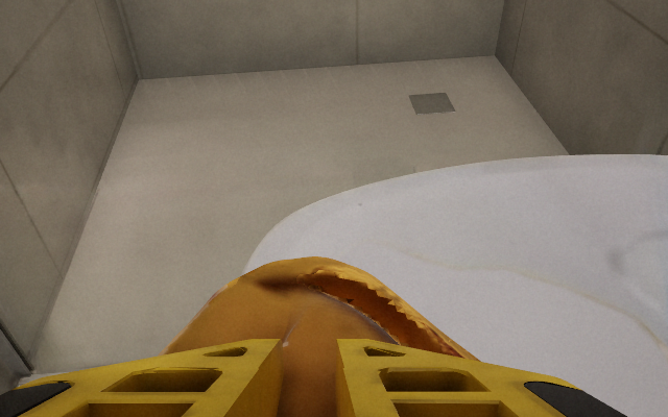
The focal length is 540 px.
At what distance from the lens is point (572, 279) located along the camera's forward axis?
1.142ft

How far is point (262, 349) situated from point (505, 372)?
0.034m

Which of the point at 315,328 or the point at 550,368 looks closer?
the point at 315,328

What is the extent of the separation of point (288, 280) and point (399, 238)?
0.854ft

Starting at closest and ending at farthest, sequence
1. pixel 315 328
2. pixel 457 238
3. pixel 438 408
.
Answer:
pixel 438 408 < pixel 315 328 < pixel 457 238

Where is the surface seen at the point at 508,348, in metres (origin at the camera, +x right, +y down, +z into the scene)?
(0.101, 0.081, 0.310)

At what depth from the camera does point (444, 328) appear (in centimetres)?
32.2

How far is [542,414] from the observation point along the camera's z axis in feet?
0.165

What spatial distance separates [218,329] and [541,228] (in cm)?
32.5

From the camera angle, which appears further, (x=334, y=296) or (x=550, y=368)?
(x=550, y=368)

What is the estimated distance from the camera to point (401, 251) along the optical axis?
372 millimetres

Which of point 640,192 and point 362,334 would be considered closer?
point 362,334

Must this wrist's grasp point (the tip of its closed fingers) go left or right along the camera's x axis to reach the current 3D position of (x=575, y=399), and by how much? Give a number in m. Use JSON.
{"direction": "right", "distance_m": 0.029}

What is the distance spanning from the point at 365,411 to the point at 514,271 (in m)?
0.326

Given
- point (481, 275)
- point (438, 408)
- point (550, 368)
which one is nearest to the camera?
point (438, 408)

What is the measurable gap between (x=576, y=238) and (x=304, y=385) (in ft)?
1.101

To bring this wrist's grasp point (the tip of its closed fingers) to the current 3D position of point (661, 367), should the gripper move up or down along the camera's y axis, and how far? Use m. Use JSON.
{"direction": "down", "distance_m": 0.061}

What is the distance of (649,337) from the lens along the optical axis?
313mm

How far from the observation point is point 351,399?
55mm

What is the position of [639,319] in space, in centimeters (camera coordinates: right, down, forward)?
(18.3, 6.7, 32.3)

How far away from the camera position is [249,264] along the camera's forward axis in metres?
0.369

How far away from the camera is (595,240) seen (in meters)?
0.375

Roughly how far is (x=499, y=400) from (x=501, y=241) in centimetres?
33.7

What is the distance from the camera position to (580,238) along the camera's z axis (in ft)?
1.237

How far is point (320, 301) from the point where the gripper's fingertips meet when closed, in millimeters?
31

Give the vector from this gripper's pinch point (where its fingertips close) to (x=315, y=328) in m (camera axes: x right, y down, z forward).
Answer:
(0.001, -0.004, 0.015)

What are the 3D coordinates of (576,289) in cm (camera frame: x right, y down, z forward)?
(15.4, 5.1, 34.2)
